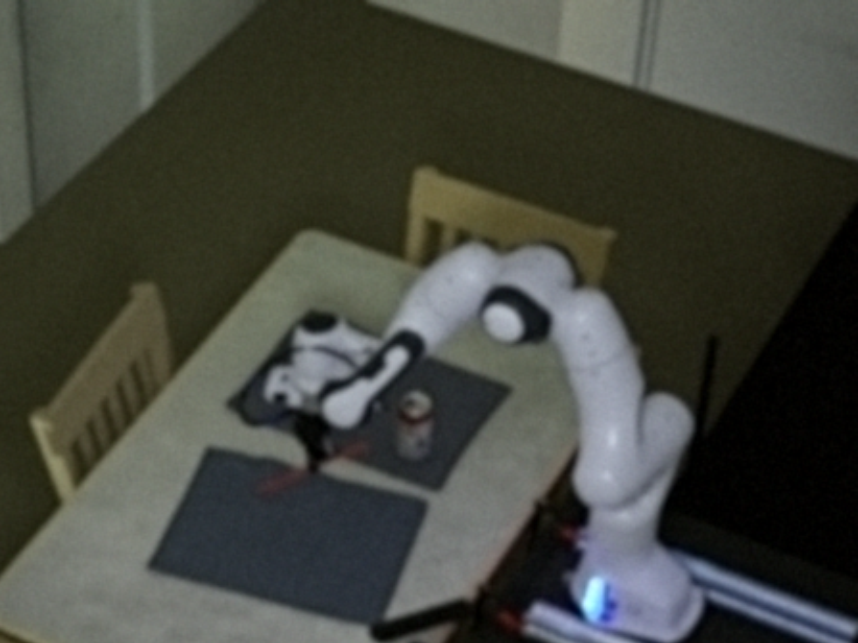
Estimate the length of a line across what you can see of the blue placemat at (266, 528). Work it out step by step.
Real size ≈ 42.8 cm
Opposite edges: (178, 505), (404, 565)
Size in the image = √((404 − 178)² + (565 − 505)²) = 234 px
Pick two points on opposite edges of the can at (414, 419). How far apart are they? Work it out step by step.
Real size ≈ 12.6 cm
Opposite edges: (412, 460), (416, 393)
Size in the image = √((416 − 412)² + (460 − 393)²) = 67 px
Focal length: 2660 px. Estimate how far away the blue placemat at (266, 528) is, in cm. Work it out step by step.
Distance from the camera = focal length × real size ÷ size in the image = 2660 × 42.8 ÷ 234 = 486.5 cm
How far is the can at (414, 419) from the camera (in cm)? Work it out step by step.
Distance from the camera = focal length × real size ÷ size in the image = 2660 × 12.6 ÷ 67 = 500.2 cm
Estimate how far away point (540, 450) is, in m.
4.935
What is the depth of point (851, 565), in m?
5.737
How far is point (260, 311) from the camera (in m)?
5.210
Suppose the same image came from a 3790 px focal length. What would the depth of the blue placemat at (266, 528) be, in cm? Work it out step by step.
Distance from the camera = focal length × real size ÷ size in the image = 3790 × 42.8 ÷ 234 = 693.2 cm
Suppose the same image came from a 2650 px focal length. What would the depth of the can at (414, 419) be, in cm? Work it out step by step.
Distance from the camera = focal length × real size ÷ size in the image = 2650 × 12.6 ÷ 67 = 498.4 cm
